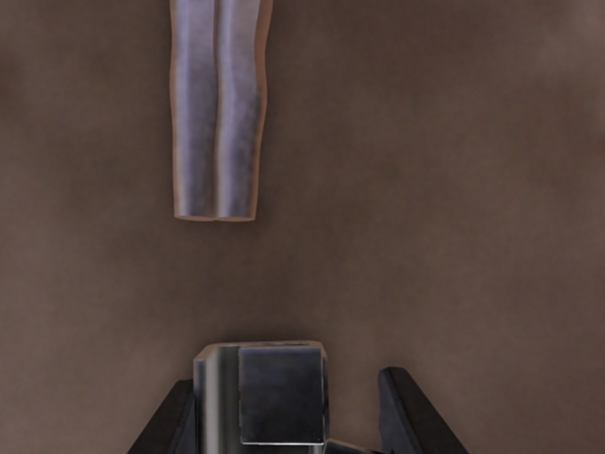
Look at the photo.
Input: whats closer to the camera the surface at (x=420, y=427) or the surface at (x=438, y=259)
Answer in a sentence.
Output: The closer one is the surface at (x=420, y=427).
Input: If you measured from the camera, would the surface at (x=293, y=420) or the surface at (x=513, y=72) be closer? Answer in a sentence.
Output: It's the surface at (x=293, y=420).
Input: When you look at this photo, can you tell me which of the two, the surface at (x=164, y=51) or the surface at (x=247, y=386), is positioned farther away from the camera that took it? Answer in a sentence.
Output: The surface at (x=164, y=51) is further away.
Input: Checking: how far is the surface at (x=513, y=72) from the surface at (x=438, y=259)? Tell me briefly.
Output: Straight line: 2.0 inches.
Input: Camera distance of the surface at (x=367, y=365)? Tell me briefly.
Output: 4.5 inches or so.
